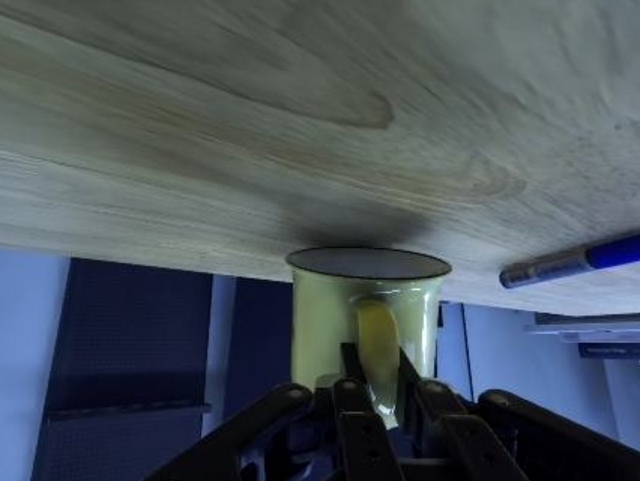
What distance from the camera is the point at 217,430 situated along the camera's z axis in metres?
0.091

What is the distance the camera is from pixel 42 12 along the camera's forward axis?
7.4 centimetres

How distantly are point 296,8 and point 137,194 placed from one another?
0.401 feet

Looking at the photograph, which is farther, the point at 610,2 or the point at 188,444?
the point at 188,444

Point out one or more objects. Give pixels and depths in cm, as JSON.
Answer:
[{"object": "marker", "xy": [534, 275], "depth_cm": 30.7}]

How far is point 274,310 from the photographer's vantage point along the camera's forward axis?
92.7 centimetres

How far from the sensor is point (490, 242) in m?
0.257

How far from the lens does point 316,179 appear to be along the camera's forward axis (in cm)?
15.3

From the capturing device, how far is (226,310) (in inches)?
35.72

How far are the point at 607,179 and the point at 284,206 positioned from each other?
14.7 cm

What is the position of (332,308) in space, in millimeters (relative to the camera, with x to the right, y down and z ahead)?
(5, 35, 175)

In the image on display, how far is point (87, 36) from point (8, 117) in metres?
0.052

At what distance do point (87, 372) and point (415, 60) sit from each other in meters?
0.843

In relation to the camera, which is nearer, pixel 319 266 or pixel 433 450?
pixel 433 450

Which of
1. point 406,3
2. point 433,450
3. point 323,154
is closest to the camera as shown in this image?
point 406,3

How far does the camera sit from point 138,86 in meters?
0.096

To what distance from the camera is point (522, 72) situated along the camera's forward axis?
0.098 meters

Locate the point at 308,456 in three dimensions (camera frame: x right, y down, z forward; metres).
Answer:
(-0.004, 0.069, 0.109)
